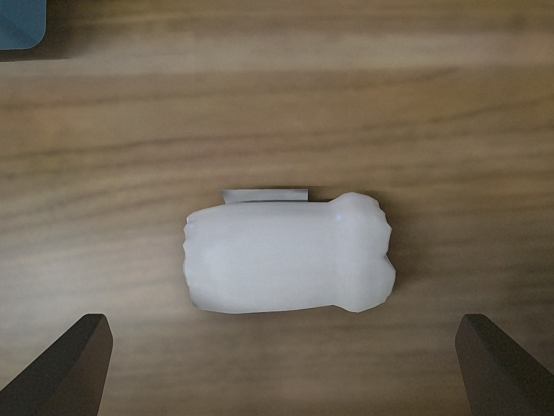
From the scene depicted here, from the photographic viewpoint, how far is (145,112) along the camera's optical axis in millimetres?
146

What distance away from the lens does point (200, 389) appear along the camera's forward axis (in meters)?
0.141

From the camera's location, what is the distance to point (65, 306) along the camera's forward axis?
143 mm

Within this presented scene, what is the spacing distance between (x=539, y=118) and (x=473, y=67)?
0.028m

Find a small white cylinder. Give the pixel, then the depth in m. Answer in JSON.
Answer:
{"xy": [341, 262], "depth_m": 0.113}

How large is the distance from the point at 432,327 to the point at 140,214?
0.103m

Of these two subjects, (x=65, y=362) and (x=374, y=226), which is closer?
(x=65, y=362)

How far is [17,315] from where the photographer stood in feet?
0.468

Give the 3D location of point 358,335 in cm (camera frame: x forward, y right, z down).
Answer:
(14.2, 2.7, 4.2)

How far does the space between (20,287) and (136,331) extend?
0.135ft

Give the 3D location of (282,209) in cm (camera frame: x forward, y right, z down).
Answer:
(12.1, 0.2, 0.1)

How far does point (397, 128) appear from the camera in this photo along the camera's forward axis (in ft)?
0.478

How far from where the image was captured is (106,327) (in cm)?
9.6

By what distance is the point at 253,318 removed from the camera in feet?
0.467

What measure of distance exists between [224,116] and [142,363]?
0.281 feet

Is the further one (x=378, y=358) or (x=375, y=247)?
(x=378, y=358)

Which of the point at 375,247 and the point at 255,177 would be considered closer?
the point at 375,247

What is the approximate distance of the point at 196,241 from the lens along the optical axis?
0.117 meters
